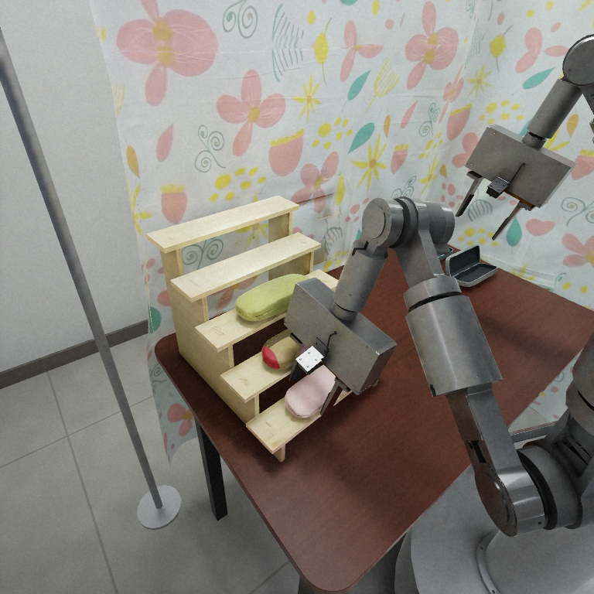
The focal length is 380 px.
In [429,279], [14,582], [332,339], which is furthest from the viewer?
[14,582]

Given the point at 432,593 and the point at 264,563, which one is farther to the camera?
the point at 264,563

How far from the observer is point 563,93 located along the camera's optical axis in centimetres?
62.2

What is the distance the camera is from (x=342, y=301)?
0.502 meters

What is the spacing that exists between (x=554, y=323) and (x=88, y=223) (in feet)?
5.429

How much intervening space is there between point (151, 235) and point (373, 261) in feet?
1.280

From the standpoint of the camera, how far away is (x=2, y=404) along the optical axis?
1577 millimetres

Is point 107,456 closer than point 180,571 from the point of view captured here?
No

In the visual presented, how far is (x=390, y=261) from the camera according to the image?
1.194 metres

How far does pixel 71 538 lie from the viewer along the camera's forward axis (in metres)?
1.185

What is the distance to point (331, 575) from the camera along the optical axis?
503mm

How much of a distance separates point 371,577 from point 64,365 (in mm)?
1545

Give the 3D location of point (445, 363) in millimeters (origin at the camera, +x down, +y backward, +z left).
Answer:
(67, -379, -149)

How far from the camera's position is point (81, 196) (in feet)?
4.858

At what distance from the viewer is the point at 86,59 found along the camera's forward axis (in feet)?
4.217

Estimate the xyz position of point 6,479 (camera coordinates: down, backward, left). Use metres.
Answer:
(0.639, -1.328, 1.019)

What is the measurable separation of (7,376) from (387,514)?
1746 mm
